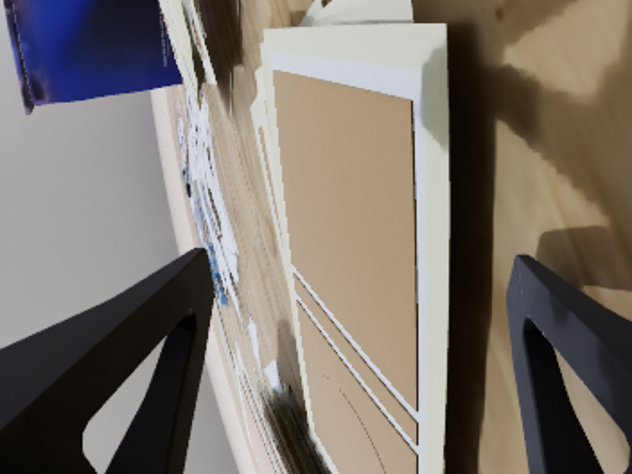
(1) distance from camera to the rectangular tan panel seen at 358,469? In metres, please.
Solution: The rectangular tan panel seen at 358,469 sits about 0.251m away.
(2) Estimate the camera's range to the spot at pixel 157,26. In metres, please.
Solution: Roughly 0.727m from the viewpoint.
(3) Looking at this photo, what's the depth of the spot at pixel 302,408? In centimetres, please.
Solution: About 43.1cm from the camera.
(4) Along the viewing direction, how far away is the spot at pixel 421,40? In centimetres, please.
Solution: Its depth is about 11.7cm.
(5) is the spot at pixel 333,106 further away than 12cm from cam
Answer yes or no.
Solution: yes
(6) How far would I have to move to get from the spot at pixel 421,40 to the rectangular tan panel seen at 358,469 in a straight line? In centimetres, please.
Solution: Roughly 21.2cm in a straight line.
